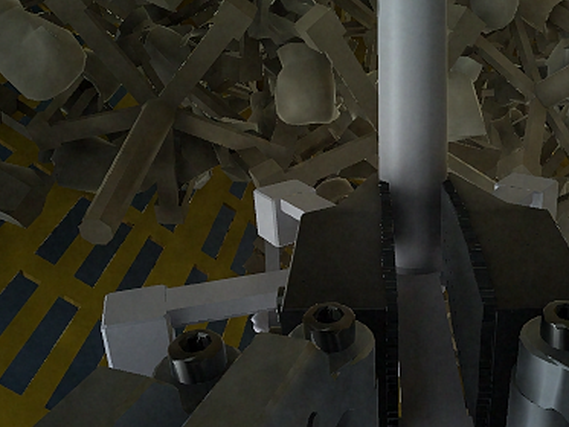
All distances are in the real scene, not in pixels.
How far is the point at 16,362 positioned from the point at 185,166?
0.512 metres

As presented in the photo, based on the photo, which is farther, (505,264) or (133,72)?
(133,72)

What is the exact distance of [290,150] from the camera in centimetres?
27.9

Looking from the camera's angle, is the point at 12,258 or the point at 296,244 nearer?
the point at 296,244

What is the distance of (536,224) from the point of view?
0.291 feet

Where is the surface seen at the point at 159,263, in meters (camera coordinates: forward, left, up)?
(0.337, 0.062, -0.025)

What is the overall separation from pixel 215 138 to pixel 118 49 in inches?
2.00

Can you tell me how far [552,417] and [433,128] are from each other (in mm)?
59

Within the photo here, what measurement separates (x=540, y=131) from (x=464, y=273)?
0.212m

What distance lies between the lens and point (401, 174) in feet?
0.374

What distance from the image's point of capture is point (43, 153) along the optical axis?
309mm

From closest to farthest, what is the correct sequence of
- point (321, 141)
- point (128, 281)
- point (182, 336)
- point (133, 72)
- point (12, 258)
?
1. point (182, 336)
2. point (133, 72)
3. point (12, 258)
4. point (321, 141)
5. point (128, 281)

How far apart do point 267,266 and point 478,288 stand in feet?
0.348

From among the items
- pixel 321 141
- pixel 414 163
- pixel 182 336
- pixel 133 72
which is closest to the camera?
pixel 182 336

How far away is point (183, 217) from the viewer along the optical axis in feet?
1.016

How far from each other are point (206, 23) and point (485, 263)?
13.48 inches

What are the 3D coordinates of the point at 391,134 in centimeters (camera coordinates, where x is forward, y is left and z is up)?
(11.3, -1.9, 1.4)

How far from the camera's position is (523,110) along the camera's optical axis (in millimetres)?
417

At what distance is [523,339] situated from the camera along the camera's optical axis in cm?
6.4

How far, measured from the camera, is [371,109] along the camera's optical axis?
25.4 cm

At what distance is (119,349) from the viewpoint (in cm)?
11.4

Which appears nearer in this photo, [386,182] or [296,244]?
[296,244]

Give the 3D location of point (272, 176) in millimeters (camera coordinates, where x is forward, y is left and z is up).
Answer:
(251, 4, 14)
